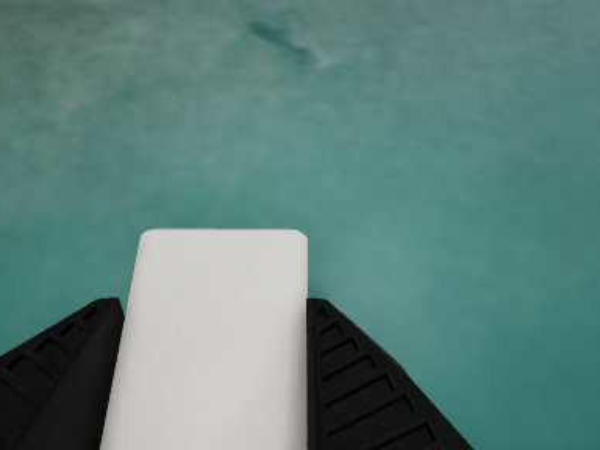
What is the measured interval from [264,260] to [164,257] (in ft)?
0.072

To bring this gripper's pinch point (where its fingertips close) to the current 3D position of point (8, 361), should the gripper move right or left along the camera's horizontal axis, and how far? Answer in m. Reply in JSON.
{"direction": "left", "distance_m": 0.032}

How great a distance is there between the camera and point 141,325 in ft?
0.270

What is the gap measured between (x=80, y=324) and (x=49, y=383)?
0.013 m

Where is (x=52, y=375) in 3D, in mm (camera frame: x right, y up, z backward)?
(-41, -25, -67)

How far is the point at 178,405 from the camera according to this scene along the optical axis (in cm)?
7.6

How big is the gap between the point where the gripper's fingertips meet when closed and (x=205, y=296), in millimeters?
13

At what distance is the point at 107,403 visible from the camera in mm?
79

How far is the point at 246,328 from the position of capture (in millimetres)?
82

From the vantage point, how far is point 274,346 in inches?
3.15

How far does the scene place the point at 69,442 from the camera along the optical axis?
0.221ft

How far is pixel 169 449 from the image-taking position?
0.073 m

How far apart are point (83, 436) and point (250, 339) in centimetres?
3.3

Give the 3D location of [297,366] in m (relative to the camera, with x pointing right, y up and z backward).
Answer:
(0.000, -0.028, -0.079)

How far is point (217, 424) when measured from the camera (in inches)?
2.93

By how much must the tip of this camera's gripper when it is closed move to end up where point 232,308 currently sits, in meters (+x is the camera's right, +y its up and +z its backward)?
(0.004, 0.009, 0.007)

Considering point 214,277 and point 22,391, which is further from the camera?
point 214,277

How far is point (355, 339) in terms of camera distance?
7.3 cm

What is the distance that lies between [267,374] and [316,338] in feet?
0.043

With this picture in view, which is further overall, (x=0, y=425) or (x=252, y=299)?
(x=252, y=299)

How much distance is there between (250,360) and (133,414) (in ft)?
0.077

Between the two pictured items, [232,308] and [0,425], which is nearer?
[0,425]

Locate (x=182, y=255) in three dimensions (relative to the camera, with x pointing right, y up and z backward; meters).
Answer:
(-0.026, -0.007, -0.088)
